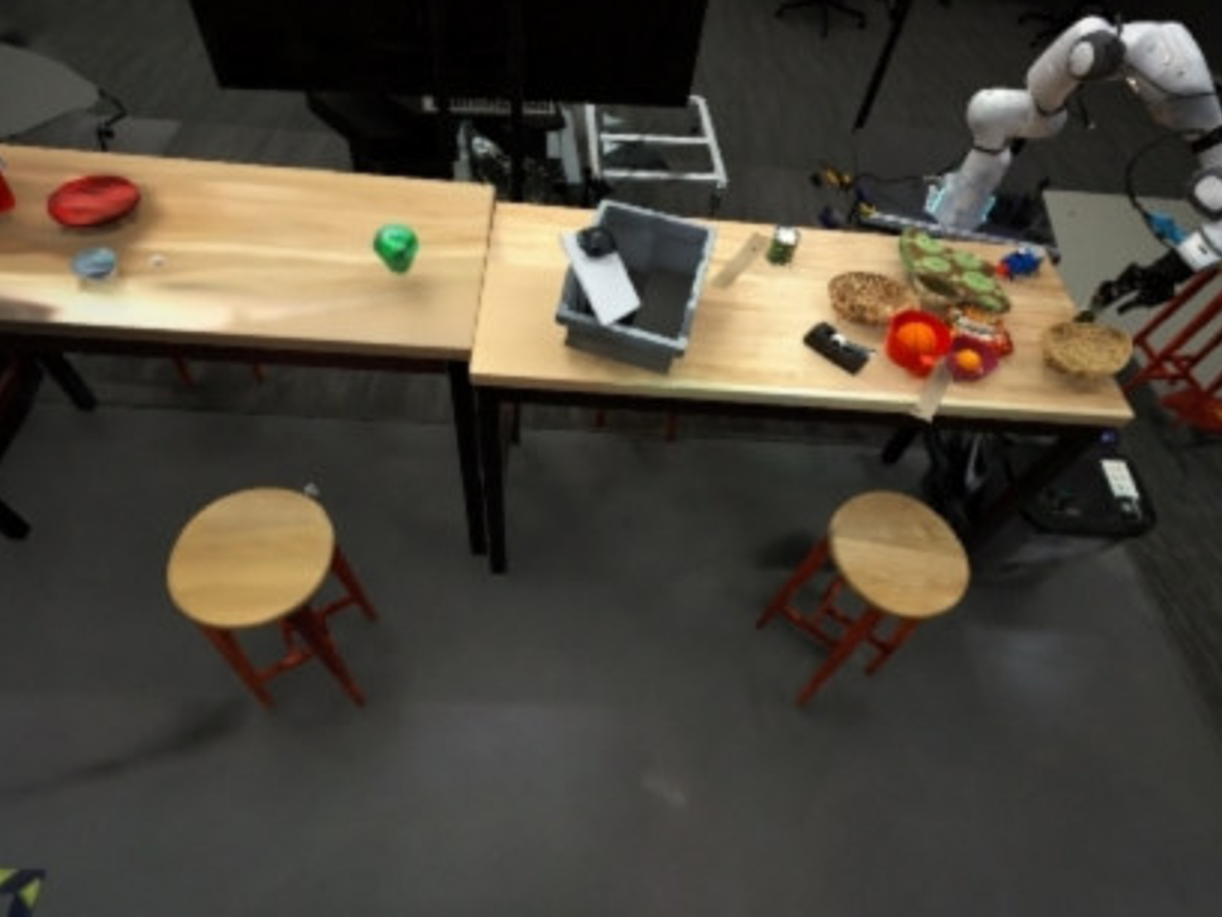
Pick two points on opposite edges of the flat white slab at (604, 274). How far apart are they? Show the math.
Real size ≈ 20.1 cm
Edges: (582, 230), (624, 314)
Size in the image = √((624 - 582)² + (314 - 230)²) = 94 px
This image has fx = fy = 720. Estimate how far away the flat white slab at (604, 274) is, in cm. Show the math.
Distance = focal length · real size / size in the image = 720 · 20.1 / 94 = 154.0 cm
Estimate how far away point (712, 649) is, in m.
2.26
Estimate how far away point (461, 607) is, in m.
2.27
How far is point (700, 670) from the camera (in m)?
2.22
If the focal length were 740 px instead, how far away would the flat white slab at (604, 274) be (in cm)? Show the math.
Distance = focal length · real size / size in the image = 740 · 20.1 / 94 = 158.2 cm
